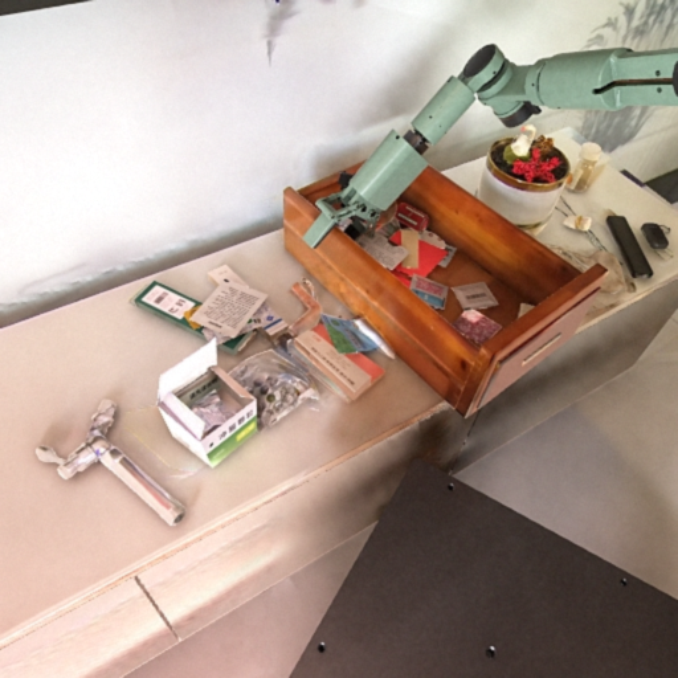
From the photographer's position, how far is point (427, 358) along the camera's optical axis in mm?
810

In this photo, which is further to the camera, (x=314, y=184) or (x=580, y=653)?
(x=314, y=184)

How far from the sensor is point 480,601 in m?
0.678

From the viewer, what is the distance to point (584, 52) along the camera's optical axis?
0.649 meters

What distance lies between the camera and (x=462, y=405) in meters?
0.797

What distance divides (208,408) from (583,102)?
568 mm

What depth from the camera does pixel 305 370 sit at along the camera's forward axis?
83.9cm

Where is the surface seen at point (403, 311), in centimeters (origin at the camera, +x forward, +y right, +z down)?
(80.2, 8.8, -3.7)

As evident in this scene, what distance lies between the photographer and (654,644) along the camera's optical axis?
661 mm

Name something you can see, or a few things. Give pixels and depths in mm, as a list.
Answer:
- wooden drawer (546, 282): 873 mm
- black remote control (633, 258): 1017 mm
- chrome tap (105, 417): 751 mm

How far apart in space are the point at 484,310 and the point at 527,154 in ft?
0.965

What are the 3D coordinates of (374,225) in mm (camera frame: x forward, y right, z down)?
(900, 54, -175)

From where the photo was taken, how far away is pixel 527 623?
0.667 m

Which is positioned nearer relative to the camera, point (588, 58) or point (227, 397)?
point (588, 58)

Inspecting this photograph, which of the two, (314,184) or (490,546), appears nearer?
(490,546)

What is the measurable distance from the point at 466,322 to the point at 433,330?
142 millimetres

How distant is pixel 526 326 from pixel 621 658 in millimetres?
388

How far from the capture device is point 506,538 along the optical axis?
0.727 meters
